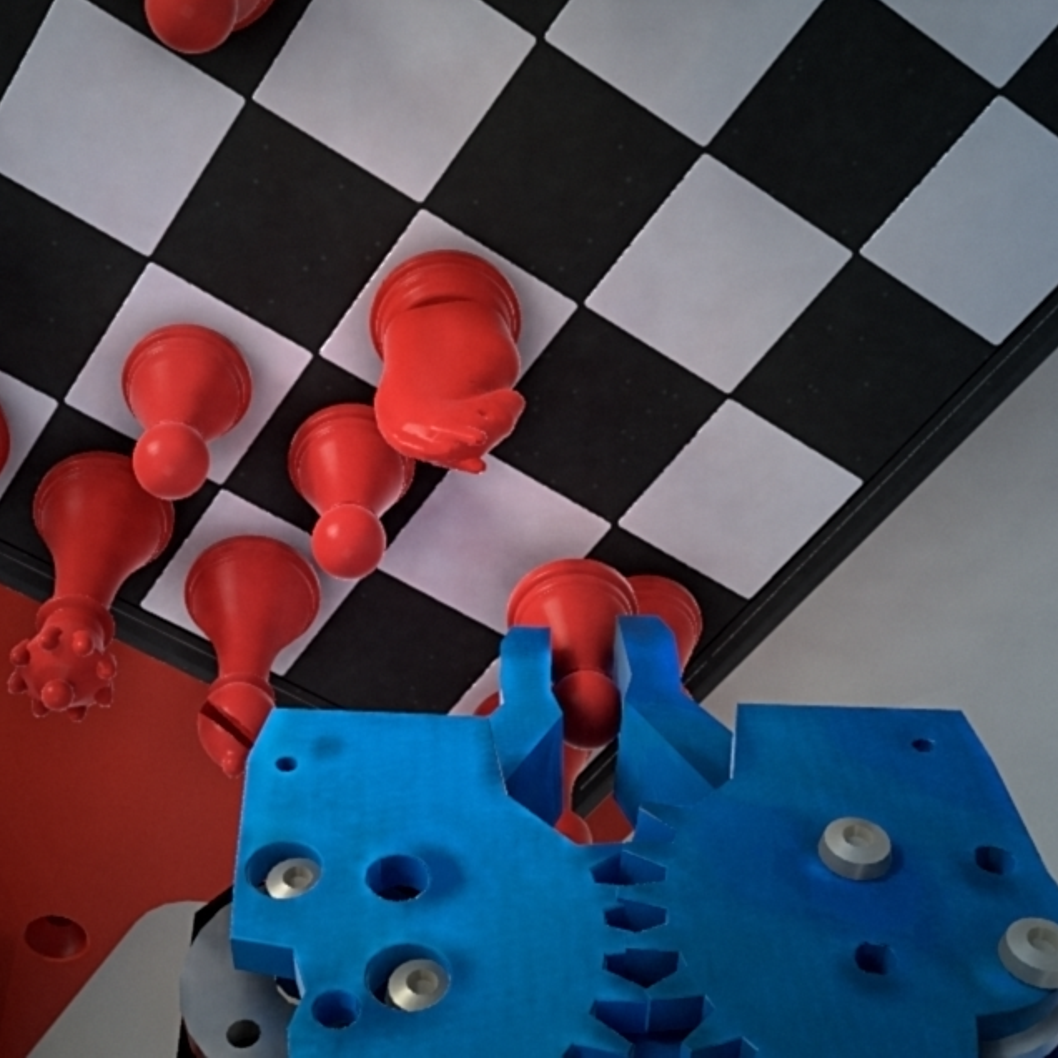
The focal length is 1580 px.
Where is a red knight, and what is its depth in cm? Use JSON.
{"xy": [469, 308], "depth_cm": 17.0}
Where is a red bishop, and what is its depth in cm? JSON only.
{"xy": [238, 579], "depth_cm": 19.2}
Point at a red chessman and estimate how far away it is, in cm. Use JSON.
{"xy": [72, 506], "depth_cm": 18.4}
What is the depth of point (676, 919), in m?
0.109
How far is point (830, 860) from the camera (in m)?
0.112
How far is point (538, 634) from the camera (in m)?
0.168
